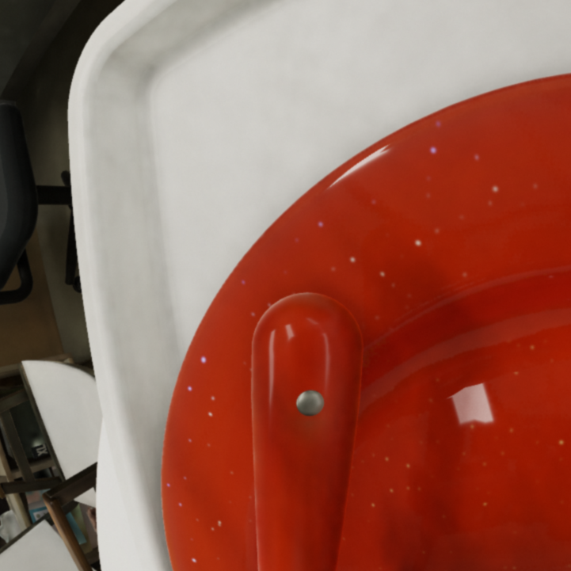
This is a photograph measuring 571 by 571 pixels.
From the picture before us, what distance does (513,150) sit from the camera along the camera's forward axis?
0.073 metres

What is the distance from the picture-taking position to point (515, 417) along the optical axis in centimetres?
9.4

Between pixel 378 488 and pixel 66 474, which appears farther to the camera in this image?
pixel 66 474

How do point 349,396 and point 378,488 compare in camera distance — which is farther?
point 378,488

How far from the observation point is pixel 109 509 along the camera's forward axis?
0.226m

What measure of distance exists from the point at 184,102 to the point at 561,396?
0.148 m

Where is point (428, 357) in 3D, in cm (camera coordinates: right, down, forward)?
(3.4, 1.7, 10.4)

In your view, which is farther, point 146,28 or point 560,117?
point 146,28

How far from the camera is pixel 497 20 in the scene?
0.090 m

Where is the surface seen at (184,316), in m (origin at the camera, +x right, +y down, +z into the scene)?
(-0.036, 0.011, 0.161)

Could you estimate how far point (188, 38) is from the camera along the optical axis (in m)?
0.145

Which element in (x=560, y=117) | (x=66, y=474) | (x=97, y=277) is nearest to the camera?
(x=560, y=117)

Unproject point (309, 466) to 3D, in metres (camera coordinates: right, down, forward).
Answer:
(0.004, 0.030, 0.071)

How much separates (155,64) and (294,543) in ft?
0.538

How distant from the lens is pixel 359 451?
0.120 meters

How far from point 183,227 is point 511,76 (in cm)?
11.4

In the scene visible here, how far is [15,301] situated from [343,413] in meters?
1.140

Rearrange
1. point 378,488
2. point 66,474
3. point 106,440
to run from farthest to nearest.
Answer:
point 66,474, point 106,440, point 378,488

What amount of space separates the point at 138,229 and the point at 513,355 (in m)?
0.129

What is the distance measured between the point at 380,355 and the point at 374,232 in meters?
0.030

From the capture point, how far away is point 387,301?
0.097 meters

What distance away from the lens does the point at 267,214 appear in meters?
0.135

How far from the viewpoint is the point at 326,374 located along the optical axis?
70mm
